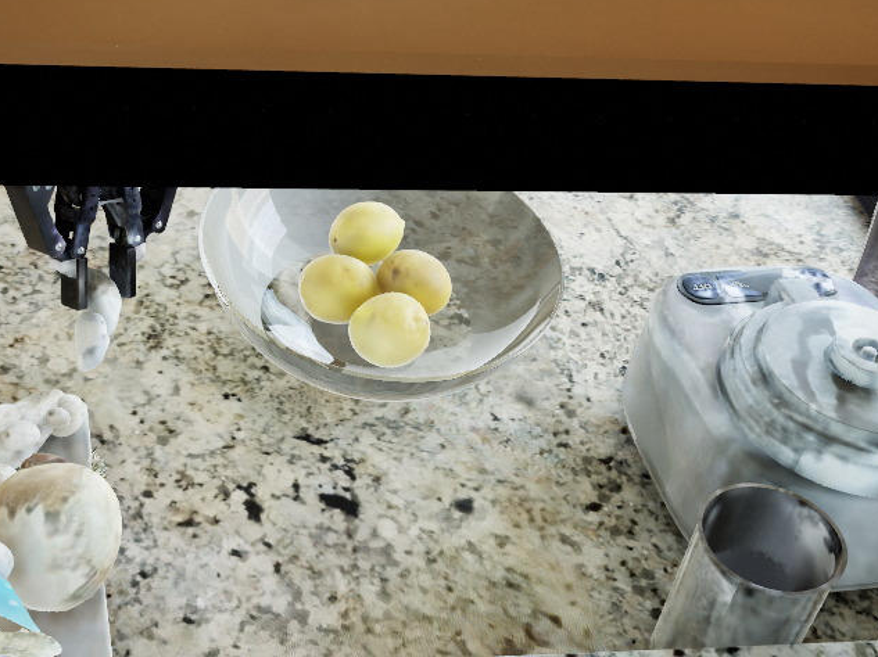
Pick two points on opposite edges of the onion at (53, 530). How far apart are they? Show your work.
Actual size ≈ 9.3 cm
Opposite edges: (34, 467), (77, 605)
Apparent size = √((77 − 34)² + (605 − 467)²) = 145 px
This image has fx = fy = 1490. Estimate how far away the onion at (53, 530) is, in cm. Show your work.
Depth = focal length × actual size / apparent size = 1490 × 9.3 / 145 = 95.6 cm
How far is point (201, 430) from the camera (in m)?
1.150
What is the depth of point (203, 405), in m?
1.171
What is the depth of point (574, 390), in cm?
123.1
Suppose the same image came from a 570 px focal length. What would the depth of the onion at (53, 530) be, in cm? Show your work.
Depth = focal length × actual size / apparent size = 570 × 9.3 / 145 = 36.6 cm
